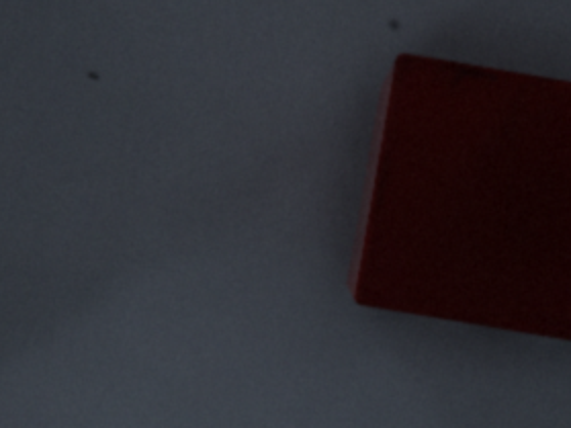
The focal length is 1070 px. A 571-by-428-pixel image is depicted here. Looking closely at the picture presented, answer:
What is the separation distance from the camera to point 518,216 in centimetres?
20.4

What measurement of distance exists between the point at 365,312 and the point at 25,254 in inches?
3.24

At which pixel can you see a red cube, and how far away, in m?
(502, 232), 0.204 m

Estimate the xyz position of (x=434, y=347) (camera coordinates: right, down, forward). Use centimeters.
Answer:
(3.6, 3.2, 25.4)

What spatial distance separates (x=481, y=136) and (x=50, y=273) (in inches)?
4.36

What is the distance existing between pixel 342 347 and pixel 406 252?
5.6 centimetres

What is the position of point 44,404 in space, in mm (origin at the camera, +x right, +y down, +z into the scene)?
(-58, 46, 256)

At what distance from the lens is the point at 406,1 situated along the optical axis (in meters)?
0.254

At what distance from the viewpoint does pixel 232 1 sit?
25.5 centimetres

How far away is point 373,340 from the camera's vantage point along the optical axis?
0.254 m

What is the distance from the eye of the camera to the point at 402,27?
0.834ft

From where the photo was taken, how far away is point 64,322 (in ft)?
0.839

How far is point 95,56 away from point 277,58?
43mm

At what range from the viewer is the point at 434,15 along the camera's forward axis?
0.833 ft

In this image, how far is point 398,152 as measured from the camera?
0.672ft
